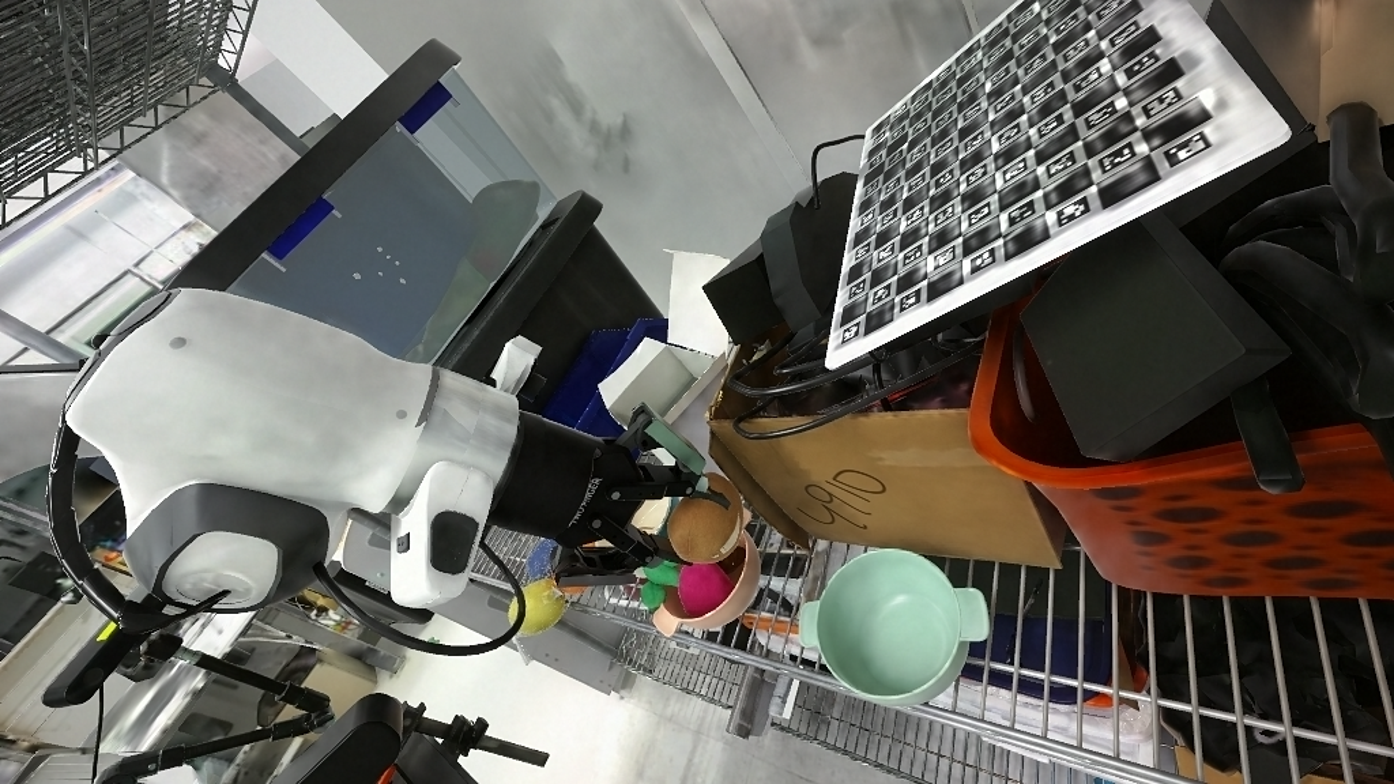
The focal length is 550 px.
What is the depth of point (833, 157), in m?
1.31
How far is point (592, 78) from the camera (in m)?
1.36
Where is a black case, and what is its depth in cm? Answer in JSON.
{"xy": [1170, 358], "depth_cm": 22.4}
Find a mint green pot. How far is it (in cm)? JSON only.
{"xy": [905, 629], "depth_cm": 47.6}
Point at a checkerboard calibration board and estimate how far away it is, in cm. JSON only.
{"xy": [1063, 100], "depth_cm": 28.5}
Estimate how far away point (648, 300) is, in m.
1.10
